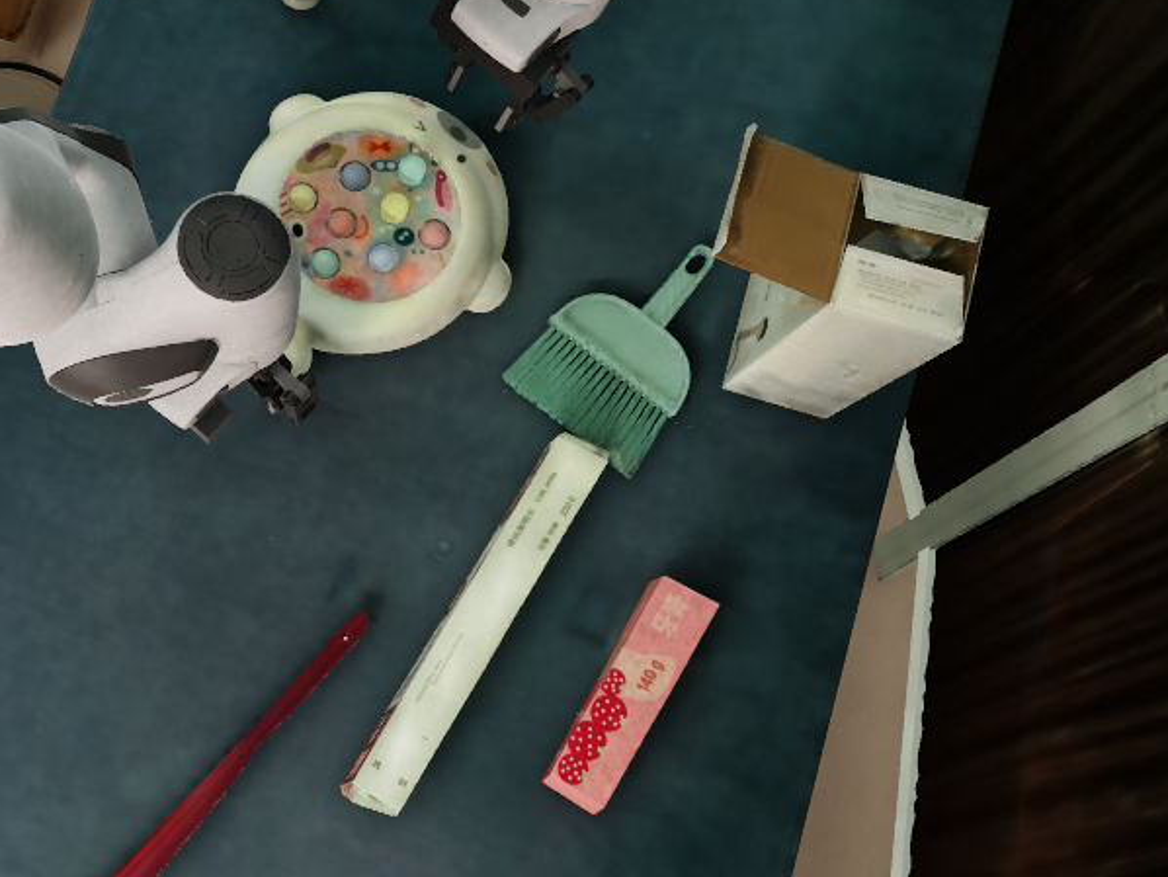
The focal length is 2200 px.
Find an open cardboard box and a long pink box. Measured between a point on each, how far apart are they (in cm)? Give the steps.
Open cardboard box: pixel (918, 315), depth ≈ 160.6 cm
Long pink box: pixel (594, 754), depth ≈ 161.6 cm
Difference in the image plane ≈ 39.9 cm
Depth difference = 161.6 − 160.6 = 1.0 cm
Straight-line distance = √(difference in the image plane² + depth difference²) = √(39.9² + 1.0²) = 39.9 cm
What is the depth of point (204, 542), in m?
1.658
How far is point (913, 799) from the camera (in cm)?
228.0
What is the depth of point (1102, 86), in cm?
192.6
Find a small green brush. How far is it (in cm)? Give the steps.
Pixel: (633, 364)
Opposite edges: (583, 297), (689, 378)
Size in pixels = √((689 − 583)² + (378 − 297)²) = 133 px
Real size ≈ 10.5 cm
Distance from the camera = focal length × real size / size in pixels = 2200 × 10.5 / 133 = 173.7 cm
